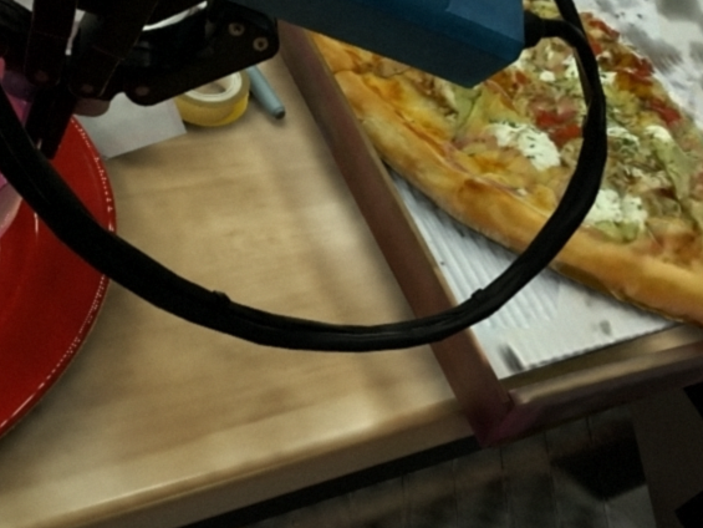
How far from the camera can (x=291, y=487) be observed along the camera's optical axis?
0.369 m

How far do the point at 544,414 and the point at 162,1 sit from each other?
223 mm

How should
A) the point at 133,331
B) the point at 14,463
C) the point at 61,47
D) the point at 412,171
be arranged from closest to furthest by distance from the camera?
1. the point at 61,47
2. the point at 14,463
3. the point at 133,331
4. the point at 412,171

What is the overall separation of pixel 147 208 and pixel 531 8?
0.964 ft

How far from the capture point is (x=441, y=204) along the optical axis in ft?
1.404

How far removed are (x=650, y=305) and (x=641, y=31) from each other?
0.253 m

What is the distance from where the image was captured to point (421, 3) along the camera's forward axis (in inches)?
7.08

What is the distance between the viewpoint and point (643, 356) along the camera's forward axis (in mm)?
353

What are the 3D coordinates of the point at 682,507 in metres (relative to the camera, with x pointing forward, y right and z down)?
(1.424, 0.567, 0.417)

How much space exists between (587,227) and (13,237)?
27.5cm

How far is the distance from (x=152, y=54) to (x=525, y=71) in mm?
272

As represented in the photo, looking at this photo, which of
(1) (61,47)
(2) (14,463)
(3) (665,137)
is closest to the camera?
(1) (61,47)

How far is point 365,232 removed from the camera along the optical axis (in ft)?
1.391

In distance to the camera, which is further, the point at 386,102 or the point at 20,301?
the point at 386,102

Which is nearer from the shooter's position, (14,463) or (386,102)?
(14,463)

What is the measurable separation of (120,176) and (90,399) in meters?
0.121

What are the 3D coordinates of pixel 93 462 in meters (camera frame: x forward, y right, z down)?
(0.323, -0.098, 0.076)

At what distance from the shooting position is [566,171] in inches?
17.84

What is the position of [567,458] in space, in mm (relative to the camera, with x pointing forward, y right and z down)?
(693, 180, 162)

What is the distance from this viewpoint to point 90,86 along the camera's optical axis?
11.65 inches

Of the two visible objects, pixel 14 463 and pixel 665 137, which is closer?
pixel 14 463

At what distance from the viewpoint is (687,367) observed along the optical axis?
1.226 feet

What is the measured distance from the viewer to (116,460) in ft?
1.069
